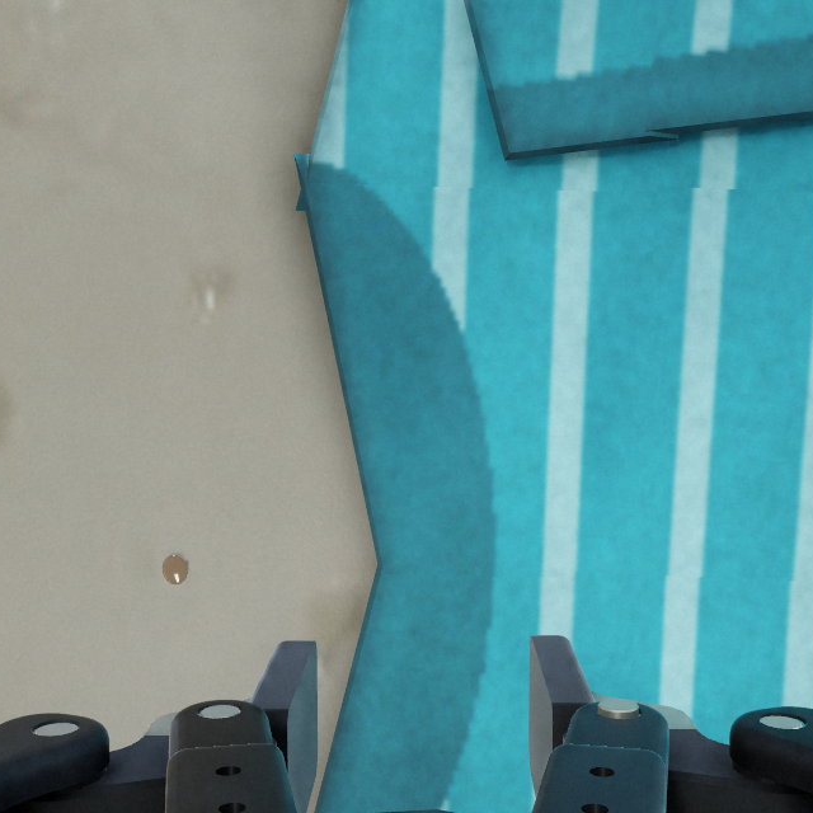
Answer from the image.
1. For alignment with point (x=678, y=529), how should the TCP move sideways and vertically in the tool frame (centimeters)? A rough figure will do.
right: 5 centimetres, up: 2 centimetres
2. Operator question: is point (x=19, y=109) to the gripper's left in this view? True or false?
true
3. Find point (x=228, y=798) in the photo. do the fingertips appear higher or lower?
higher
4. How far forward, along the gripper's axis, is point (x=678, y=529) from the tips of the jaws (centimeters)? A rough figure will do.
6 centimetres
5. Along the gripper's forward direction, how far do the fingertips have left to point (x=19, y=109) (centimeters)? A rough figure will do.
6 centimetres
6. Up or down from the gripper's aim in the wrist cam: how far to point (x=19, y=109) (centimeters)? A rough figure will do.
up: 10 centimetres
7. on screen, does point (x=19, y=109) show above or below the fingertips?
above
